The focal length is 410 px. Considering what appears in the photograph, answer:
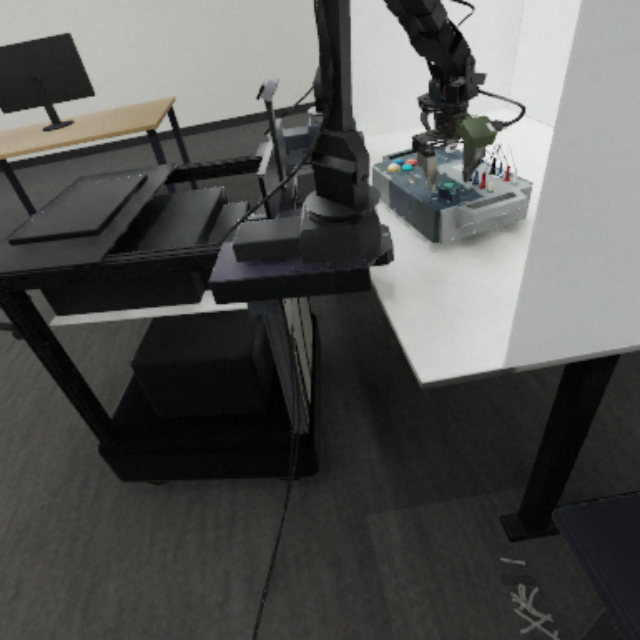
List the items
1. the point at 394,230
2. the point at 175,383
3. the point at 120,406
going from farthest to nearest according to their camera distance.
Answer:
the point at 120,406, the point at 175,383, the point at 394,230

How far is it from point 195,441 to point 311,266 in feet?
2.44

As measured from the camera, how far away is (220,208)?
3.672 ft

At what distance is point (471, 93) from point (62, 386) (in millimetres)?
1125

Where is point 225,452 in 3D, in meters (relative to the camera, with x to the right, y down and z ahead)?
(-0.268, 0.371, 1.179)

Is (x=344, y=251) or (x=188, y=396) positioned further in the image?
(x=188, y=396)

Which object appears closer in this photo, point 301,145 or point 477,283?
point 477,283

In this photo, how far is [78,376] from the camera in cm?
104.7

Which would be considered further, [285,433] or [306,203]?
[285,433]

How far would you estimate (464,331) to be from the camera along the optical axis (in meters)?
0.68

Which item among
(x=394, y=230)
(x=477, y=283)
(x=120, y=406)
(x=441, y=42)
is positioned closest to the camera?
(x=441, y=42)

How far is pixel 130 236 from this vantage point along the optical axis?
0.99 metres

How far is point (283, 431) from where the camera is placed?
1169 mm

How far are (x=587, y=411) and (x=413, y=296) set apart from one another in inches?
15.20

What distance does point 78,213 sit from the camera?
36.98 inches

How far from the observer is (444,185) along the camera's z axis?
85.1 cm

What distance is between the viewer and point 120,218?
924 mm

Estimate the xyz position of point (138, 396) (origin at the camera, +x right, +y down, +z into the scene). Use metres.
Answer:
(-0.585, 0.246, 1.325)

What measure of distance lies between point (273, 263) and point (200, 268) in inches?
6.91

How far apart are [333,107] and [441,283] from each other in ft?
1.24

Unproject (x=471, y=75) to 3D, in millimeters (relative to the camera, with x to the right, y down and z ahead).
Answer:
(262, -425, 707)

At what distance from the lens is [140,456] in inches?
47.27

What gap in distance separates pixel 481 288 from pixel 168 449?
936mm
